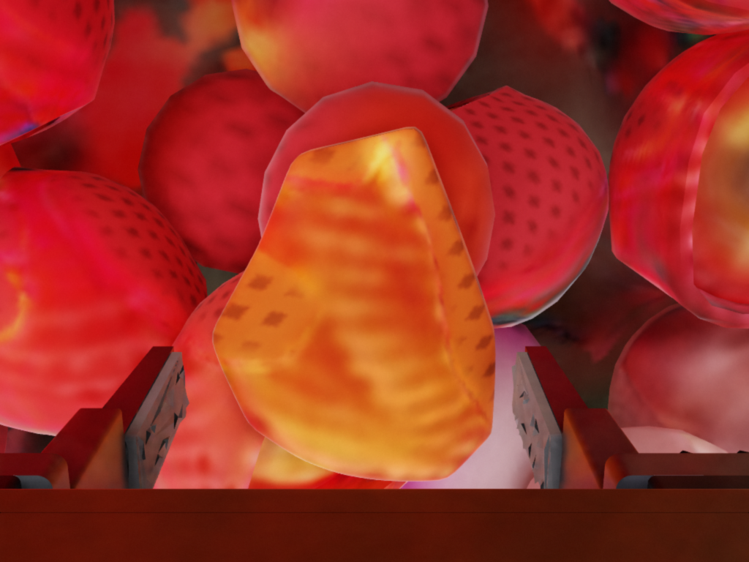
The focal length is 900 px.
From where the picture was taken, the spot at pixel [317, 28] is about 0.23 metres away.
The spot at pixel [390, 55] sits 0.09 metres from the gripper's fingertips.
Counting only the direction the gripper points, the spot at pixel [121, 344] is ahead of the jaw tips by 0.03 metres.
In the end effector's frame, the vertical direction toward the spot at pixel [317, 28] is up.
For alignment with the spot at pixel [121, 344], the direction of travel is left.
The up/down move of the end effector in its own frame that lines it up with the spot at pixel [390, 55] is 0.06 metres up.
